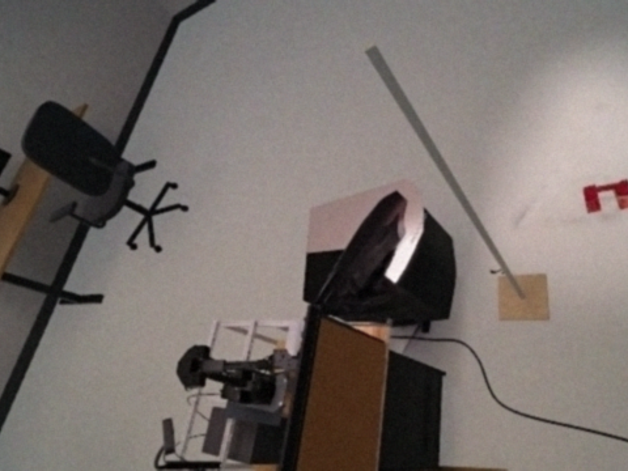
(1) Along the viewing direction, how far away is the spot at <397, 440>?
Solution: Approximately 1.21 metres.
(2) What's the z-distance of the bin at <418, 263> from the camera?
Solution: Approximately 1.48 metres.
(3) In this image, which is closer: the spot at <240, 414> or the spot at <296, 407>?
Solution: The spot at <296, 407>.
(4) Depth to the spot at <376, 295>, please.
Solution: Approximately 1.41 metres.
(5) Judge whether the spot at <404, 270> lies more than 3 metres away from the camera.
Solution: No.
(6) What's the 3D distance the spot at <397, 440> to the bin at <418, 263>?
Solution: Approximately 0.59 metres.
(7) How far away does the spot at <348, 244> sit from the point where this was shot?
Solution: Approximately 1.52 metres.
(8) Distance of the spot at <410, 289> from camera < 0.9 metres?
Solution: No.
